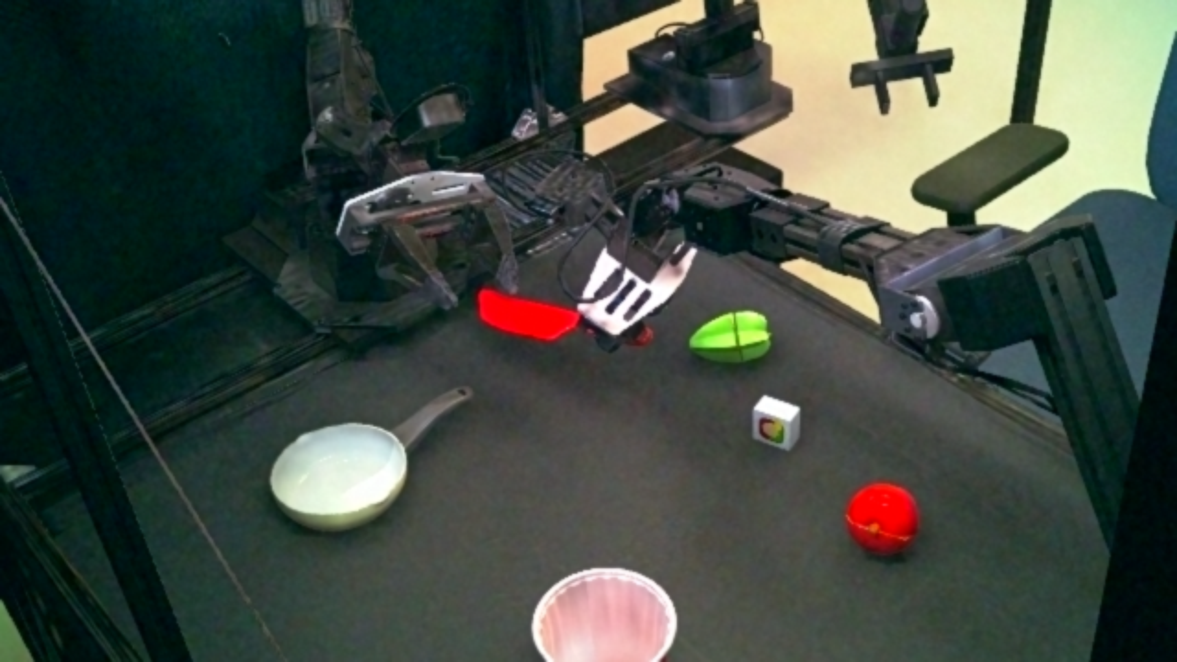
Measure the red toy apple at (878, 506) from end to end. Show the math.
True size ≈ 5.4 cm
Edge pixels: (853, 499), (919, 518)
Size in pixels = √((919 − 853)² + (518 − 499)²) = 69 px
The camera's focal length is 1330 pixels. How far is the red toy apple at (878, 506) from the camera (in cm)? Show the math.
Distance from the camera = focal length × true size / size in pixels = 1330 × 5.4 / 69 = 104.1 cm
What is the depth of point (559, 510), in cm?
116.7
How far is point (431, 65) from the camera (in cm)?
156.6
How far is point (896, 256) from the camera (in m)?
0.810
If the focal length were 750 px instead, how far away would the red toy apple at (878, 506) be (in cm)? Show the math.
Distance from the camera = focal length × true size / size in pixels = 750 × 5.4 / 69 = 58.7 cm
